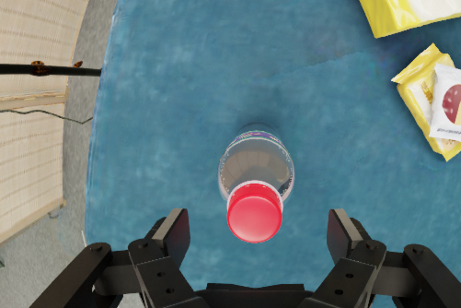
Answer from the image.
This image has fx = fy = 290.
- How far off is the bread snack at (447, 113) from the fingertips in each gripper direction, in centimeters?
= right 23.5 / up 5.3 / forward 18.1
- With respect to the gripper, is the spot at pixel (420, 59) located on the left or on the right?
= right
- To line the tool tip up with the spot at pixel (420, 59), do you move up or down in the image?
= up
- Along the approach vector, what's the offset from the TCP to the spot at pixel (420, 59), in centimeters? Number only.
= 22.5
